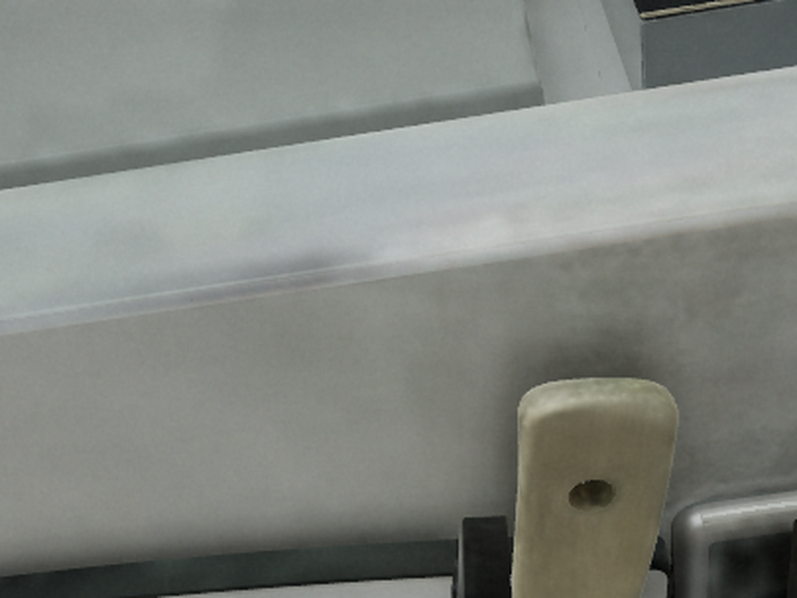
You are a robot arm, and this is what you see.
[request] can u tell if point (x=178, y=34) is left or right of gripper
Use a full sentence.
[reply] With respect to the fingers, point (x=178, y=34) is located on the left.
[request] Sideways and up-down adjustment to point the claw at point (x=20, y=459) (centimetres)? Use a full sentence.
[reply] For a straight-on approach to point (x=20, y=459), shift the end effector 10.9 cm left and 1.0 cm up.
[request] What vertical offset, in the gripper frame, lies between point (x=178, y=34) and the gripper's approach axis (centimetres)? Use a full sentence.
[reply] Viewed through the wrist-mounted camera, point (x=178, y=34) is displaced vertically from the gripper's boresight by 8.7 cm up.
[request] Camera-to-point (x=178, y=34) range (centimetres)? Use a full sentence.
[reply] Along the camera's viewing axis, point (x=178, y=34) is 26.8 cm out.
